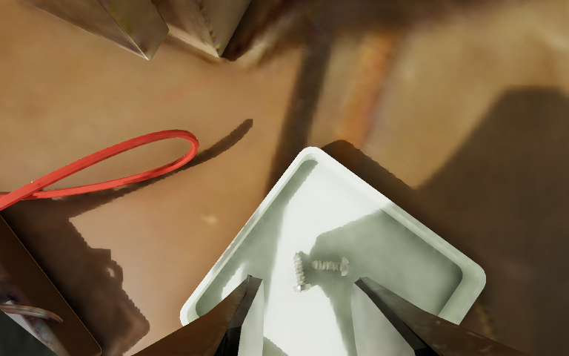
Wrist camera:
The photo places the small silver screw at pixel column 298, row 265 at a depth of 14.9 cm.
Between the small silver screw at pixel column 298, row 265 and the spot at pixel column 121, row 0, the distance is 10.4 cm.
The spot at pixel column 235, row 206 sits 16.0 cm from the camera.
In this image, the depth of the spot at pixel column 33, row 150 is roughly 16.3 cm.
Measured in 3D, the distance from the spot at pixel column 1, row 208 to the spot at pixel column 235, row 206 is 7.7 cm.
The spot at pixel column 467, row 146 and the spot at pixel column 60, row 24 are 17.9 cm apart.
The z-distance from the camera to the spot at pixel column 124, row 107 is 16.6 cm.
